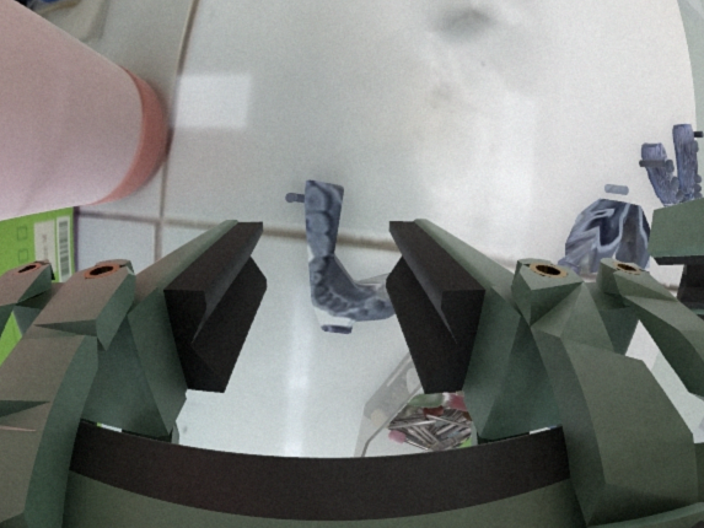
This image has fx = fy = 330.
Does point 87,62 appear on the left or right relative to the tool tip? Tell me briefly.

Left, as far as I can tell.

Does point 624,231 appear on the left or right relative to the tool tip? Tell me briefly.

Right, as far as I can tell.

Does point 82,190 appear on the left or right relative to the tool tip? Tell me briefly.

Left, as far as I can tell.

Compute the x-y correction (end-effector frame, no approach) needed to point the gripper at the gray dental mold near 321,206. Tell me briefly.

Shift it 0.3 centimeters left and 0.6 centimeters up.

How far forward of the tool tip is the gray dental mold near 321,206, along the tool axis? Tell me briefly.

That'd be 5.0 centimeters.

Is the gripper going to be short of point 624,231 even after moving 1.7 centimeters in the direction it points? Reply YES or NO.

YES

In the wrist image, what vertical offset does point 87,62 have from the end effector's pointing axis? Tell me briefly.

Around 7.3 centimeters up, I think.

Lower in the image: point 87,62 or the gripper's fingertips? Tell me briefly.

The gripper's fingertips are lower in the image.

